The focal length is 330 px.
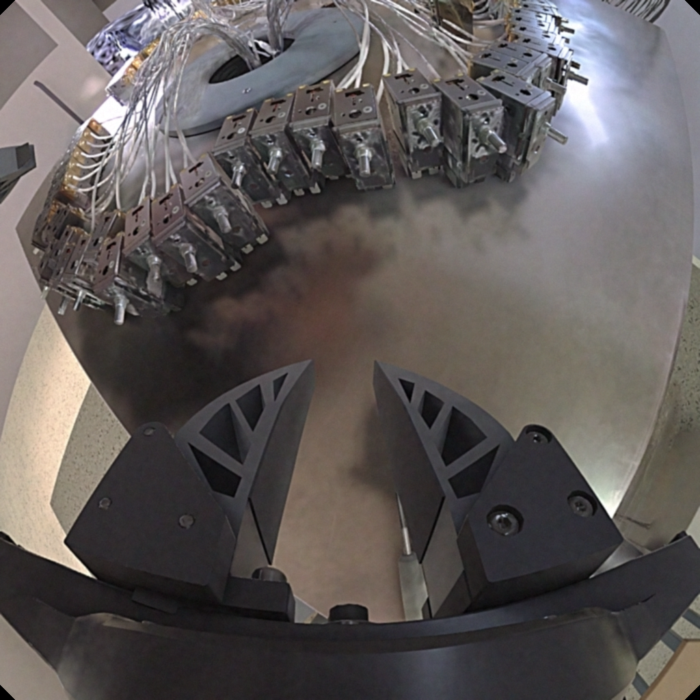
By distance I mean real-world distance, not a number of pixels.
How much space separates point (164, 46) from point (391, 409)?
0.38m

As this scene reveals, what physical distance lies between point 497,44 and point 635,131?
0.502ft

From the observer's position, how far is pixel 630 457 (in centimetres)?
12.8

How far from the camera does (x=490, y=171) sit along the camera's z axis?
0.17m

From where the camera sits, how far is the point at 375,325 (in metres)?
0.18

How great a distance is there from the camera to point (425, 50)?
240mm

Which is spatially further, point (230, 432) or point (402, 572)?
point (402, 572)

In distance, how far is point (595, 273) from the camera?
0.512 feet

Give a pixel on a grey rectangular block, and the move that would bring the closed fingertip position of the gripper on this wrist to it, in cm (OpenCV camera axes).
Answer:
(529,42), offset (12.2, -21.9, 0.9)

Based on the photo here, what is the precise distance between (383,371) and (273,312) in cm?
11.4

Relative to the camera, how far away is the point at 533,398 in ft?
0.50

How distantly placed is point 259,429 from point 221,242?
15.9cm

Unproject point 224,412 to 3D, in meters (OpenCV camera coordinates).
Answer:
(-0.031, 0.016, 0.078)

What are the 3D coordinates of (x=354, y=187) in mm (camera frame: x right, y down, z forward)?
(3, -110, 209)

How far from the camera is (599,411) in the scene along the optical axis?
14.0cm

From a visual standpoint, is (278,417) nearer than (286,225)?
Yes

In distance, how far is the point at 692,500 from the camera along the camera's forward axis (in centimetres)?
51.7
